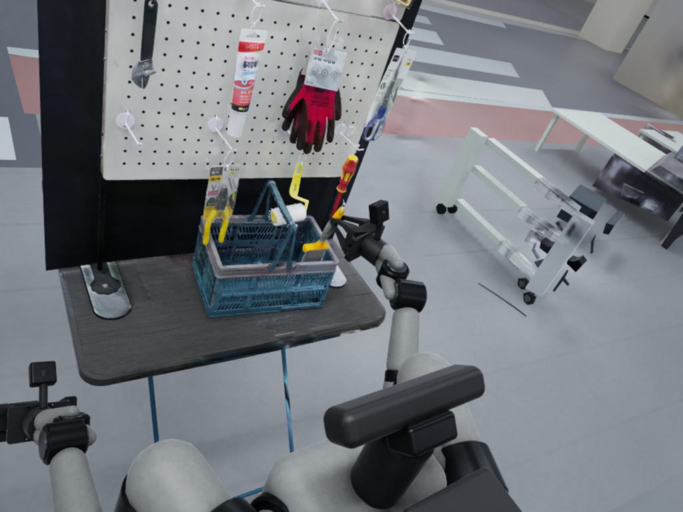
**Quick one: depth of the yellow paint roller at 298,212? Reply in plain English.**
The yellow paint roller at 298,212 is at a depth of 1.258 meters.

**please estimate depth for the blue handled scissors at 389,95
Reply in plain English.**
The camera sees the blue handled scissors at 389,95 at a depth of 1.182 meters.

**need distance the spot at pixel 351,447 to the yellow paint roller at 298,212
Reply in plain English.**
The segment joining the spot at pixel 351,447 and the yellow paint roller at 298,212 has a length of 0.856 meters.

**Identify the one closer to the camera: the spot at pixel 338,446 or the spot at pixel 151,309. Reply in plain English.**
In the depth comparison of the spot at pixel 338,446 and the spot at pixel 151,309, the closer one is the spot at pixel 338,446.

**Find the depth of the yellow handled pliers at 220,179. Reply in plain English.**
The distance from the camera to the yellow handled pliers at 220,179 is 1.118 meters.

**Give the depth of the blue basket at 245,274 relative to the camera. Reply in plain English.**
The estimated depth of the blue basket at 245,274 from the camera is 1.197 meters.

